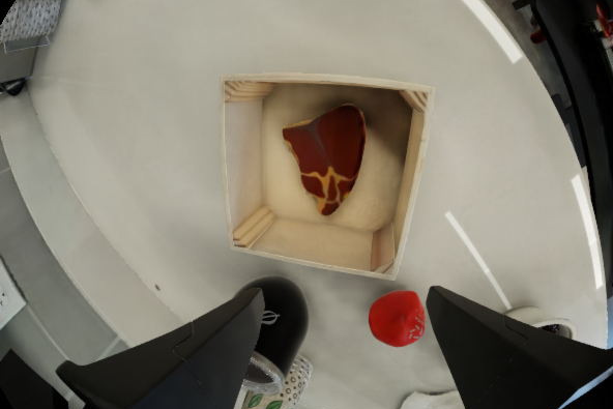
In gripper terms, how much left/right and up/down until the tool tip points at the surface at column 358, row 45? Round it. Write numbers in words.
two centimetres right / twelve centimetres up
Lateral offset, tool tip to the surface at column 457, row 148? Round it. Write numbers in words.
ten centimetres right
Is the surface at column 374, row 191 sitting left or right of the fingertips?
right
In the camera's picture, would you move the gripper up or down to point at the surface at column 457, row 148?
up
